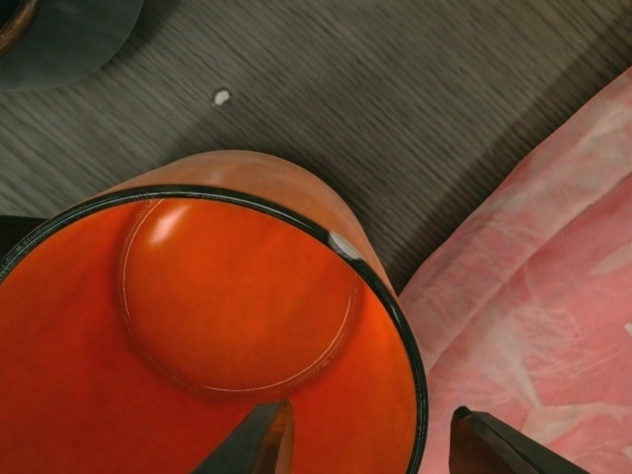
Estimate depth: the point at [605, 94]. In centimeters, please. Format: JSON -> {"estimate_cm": 17.7}
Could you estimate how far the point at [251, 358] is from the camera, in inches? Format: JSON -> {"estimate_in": 8.2}
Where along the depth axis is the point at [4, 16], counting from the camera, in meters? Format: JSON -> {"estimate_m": 0.185}
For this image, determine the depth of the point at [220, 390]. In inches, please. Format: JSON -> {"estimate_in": 8.3}
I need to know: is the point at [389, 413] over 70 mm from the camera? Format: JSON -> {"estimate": true}
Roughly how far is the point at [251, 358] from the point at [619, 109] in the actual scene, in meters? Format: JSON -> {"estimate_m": 0.127}
